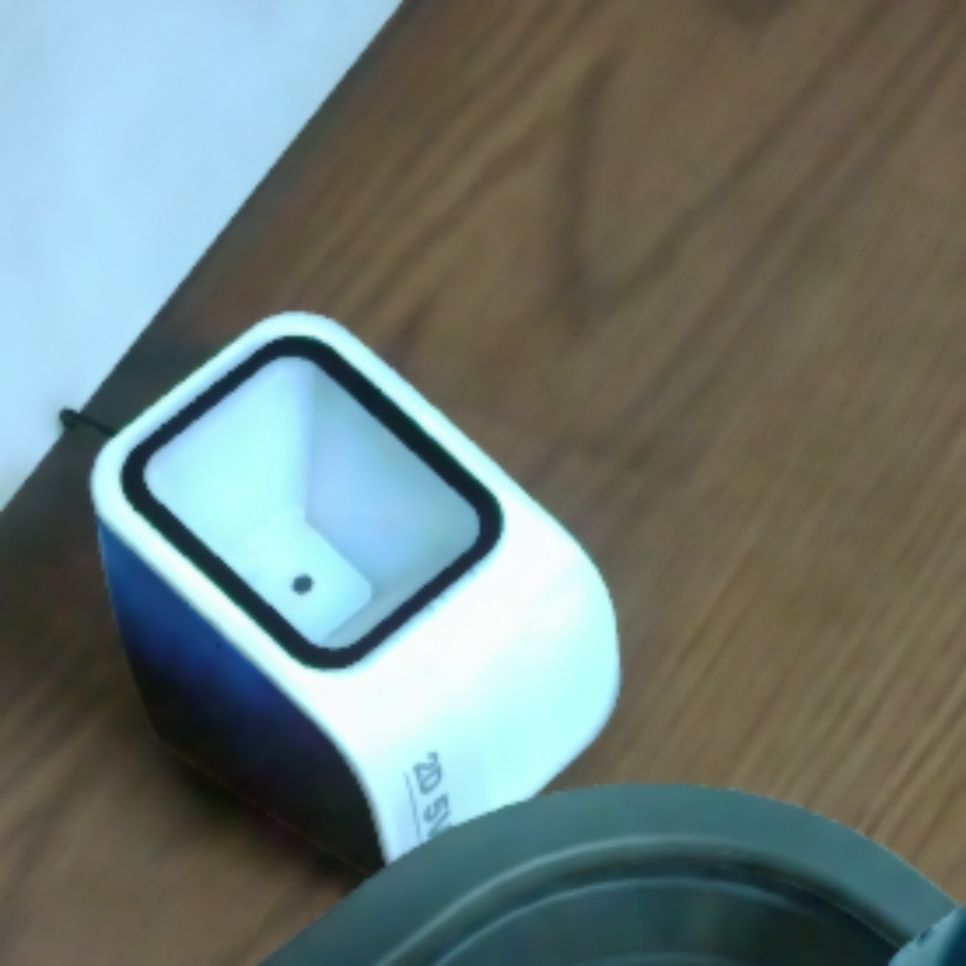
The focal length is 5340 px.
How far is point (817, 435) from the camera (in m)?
1.460
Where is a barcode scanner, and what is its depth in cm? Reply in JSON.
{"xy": [320, 554], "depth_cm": 137.5}
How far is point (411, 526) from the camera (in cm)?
136.4
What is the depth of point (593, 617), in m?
1.359
